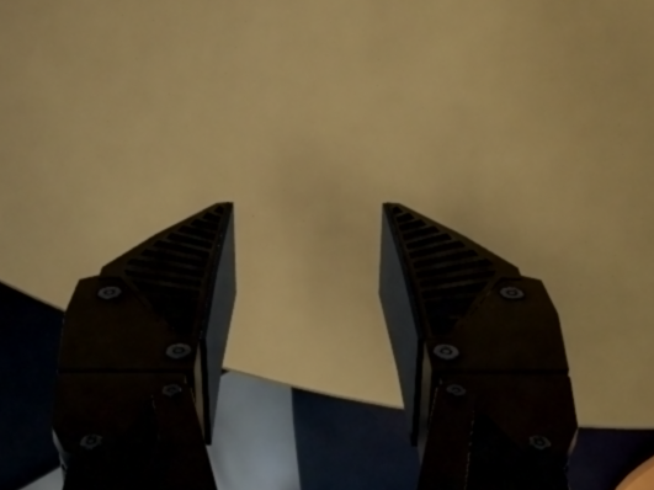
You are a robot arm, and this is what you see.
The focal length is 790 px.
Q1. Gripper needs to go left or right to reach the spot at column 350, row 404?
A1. right

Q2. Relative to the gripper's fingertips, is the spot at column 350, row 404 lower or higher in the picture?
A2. lower

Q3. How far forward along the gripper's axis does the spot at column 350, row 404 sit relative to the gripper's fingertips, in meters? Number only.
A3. 0.29

